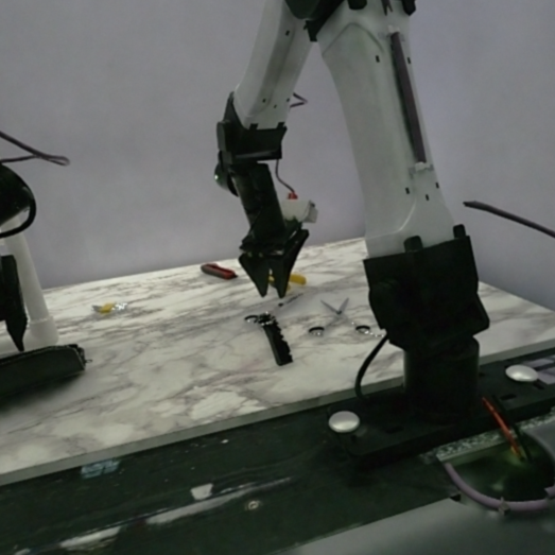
Quick check: how far is the silver scissors located at (296, 297) from the black comb located at (274, 339) (centimetres)? roughly 15.8 centimetres
How far is the silver scissors located at (296, 297) beyond the point at (116, 348) as seen from the camera (centimetres)? roughly 9.1 centimetres
The point at (256, 488) from the point at (308, 18), distance (centimetres)? roughly 37.5 centimetres
